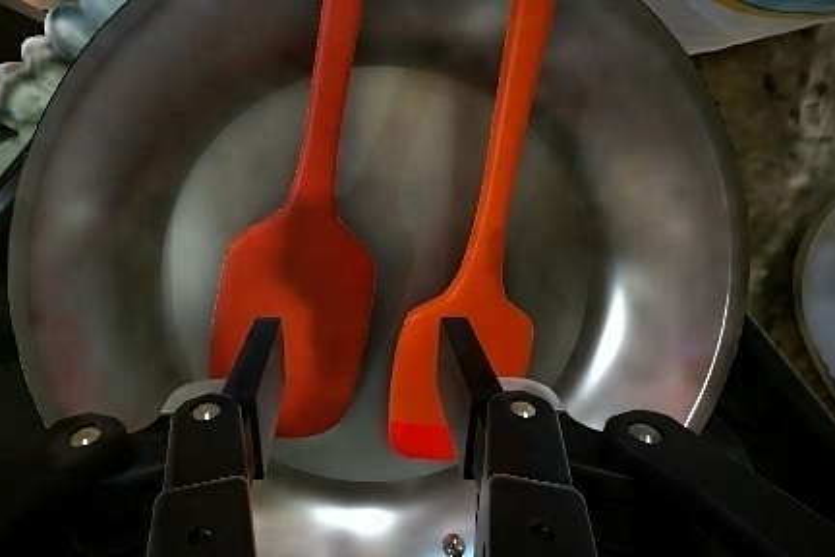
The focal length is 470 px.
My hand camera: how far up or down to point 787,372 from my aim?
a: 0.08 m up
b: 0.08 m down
b
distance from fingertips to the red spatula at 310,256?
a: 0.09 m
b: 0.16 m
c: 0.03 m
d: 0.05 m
a
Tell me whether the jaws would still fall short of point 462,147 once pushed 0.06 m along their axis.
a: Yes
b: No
a
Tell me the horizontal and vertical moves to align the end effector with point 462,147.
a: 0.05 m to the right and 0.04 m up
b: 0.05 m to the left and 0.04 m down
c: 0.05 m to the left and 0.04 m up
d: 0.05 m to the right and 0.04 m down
a
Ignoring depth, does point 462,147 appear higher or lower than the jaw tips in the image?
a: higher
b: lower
a
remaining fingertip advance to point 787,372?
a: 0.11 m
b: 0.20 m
a
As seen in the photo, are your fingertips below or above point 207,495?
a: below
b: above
b
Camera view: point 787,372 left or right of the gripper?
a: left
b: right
b
